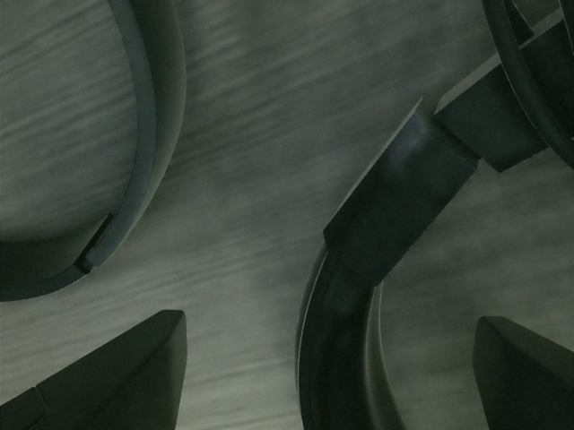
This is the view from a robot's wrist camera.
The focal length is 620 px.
**What distance is the spot at pixel (151, 47) from the camera at?**
11.9 centimeters

**Please determine how far apart the black headphones at (433, 159) and the spot at pixel (4, 253) are.**
13.3 centimeters

**distance from the spot at pixel (328, 3) to the spot at pixel (368, 134)?**
3.1 centimeters

**Is the spot at pixel (4, 253) in excess of 30 centimeters from the lens? Write 1 for yes and 0 for no.**
0

**Given the spot at pixel (368, 134) and the spot at pixel (234, 417), return the one closer to the camera.**
The spot at pixel (368, 134)

**Of the spot at pixel (148, 270) and the spot at pixel (421, 229), which lies nearer to the camera?**
The spot at pixel (421, 229)

**Tell me how far into the scene the black headphones at (433, 159) sits, measured from the camera.**
8.8 centimeters

